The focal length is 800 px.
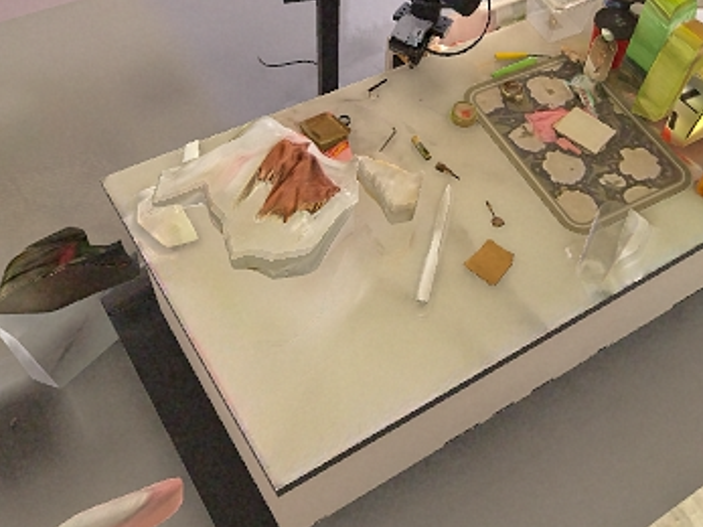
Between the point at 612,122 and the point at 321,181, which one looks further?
the point at 612,122

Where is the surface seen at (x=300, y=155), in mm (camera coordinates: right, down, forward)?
(-87, -188, 1401)

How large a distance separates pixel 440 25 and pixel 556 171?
1.145 feet

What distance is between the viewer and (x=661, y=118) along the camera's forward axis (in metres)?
1.54

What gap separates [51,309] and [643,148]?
1.12 metres

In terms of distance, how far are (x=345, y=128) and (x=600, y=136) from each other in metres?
0.49

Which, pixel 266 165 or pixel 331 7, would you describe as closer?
pixel 266 165

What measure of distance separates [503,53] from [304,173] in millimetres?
525

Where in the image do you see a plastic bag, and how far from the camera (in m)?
(319, 234), 1.282 m

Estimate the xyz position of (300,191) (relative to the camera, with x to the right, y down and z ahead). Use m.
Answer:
(-0.083, -0.119, 1.340)

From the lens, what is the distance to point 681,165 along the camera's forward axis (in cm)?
147.3

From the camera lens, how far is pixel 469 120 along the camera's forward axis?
1497 mm

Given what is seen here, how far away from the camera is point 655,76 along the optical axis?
1448 mm

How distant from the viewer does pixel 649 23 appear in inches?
56.43

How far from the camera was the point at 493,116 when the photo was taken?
5.011 ft

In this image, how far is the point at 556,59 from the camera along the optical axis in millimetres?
1623

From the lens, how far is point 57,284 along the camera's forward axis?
4.823 ft

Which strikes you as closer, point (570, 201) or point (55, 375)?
point (570, 201)
